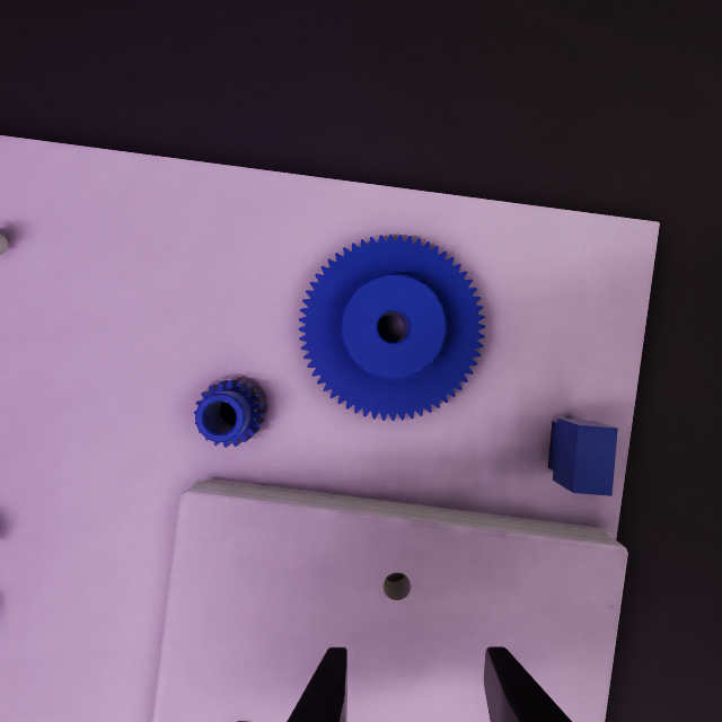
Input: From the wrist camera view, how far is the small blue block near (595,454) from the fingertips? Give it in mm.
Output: 84
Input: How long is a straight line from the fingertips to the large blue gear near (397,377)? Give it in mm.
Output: 80
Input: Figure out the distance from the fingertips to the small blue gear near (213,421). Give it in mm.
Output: 98
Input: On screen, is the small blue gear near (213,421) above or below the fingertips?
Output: above
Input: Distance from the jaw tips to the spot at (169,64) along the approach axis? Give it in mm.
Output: 120
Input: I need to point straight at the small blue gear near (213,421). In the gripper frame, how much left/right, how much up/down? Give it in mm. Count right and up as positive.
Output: -61, 29
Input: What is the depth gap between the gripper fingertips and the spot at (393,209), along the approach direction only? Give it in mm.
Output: 100
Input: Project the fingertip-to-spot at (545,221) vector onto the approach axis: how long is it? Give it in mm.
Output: 100
